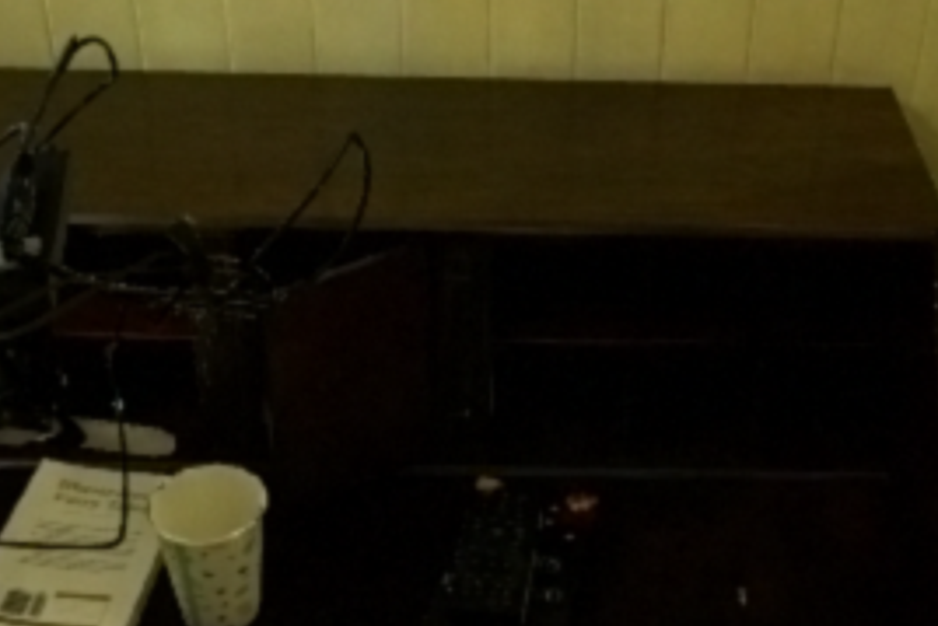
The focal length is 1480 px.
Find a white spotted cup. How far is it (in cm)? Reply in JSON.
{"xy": [218, 585], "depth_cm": 110.9}
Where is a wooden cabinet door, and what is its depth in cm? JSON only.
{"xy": [365, 330], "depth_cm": 120.8}
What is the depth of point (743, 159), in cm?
128.6
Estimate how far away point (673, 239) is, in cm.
119.5
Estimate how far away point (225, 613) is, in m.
1.131
